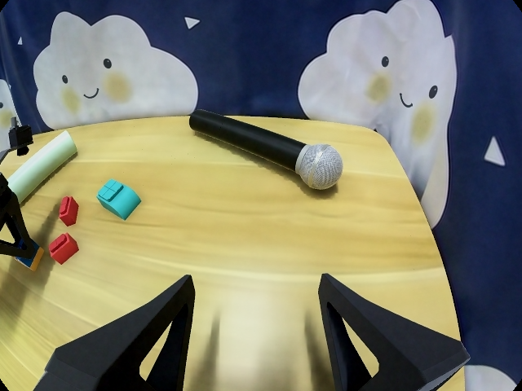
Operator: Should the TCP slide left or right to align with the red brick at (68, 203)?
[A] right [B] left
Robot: B
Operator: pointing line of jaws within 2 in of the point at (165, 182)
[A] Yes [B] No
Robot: B
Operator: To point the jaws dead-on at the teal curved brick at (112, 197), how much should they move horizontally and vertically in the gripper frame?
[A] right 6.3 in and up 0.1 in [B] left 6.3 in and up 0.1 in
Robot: B
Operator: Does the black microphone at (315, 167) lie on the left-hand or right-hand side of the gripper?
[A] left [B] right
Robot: B
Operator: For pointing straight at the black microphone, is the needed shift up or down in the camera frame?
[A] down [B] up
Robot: B
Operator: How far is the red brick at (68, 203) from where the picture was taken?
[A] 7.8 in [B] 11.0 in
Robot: A
